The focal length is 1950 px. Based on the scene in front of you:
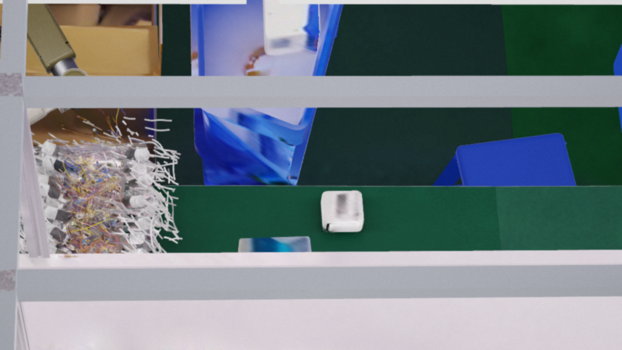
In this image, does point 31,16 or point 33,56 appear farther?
point 33,56

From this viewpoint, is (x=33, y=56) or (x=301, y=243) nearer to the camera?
(x=301, y=243)

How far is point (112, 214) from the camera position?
14.232ft

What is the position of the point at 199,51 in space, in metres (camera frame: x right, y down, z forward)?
(-0.273, -0.301, 4.768)

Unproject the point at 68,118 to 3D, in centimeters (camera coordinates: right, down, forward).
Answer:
(-61.3, -14.2, 492.0)

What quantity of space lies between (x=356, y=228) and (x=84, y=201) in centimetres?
62.5

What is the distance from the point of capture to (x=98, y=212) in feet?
14.217

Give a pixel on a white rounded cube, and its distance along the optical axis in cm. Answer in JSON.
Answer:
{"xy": [341, 206], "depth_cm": 443.9}

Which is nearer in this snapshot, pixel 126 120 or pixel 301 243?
pixel 301 243

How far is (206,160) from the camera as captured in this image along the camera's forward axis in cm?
500.2

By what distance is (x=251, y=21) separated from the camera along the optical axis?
490.9 cm

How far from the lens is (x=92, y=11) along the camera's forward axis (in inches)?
206.45

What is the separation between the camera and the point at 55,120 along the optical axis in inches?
194.01

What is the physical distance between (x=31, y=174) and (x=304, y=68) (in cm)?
143.8

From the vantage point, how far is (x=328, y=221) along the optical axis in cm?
442.5

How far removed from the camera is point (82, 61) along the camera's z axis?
4.698 m

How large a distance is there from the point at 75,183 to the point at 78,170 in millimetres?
32

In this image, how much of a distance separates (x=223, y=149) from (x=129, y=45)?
0.444 metres
